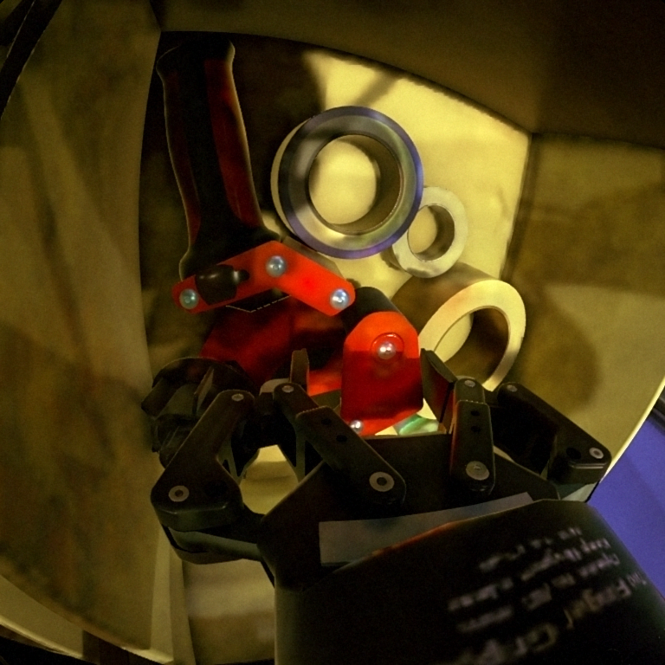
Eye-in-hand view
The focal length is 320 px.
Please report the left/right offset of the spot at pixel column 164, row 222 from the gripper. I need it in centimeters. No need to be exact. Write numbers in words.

left eleven centimetres

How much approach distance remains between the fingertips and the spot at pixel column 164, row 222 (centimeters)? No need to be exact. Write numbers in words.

two centimetres

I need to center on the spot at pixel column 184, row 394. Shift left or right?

left

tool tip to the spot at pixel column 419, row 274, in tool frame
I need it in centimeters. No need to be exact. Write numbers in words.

right four centimetres, up four centimetres, forward four centimetres

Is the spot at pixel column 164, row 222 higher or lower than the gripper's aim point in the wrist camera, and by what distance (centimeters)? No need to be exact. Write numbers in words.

up eight centimetres

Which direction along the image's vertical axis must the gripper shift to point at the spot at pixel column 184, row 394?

down

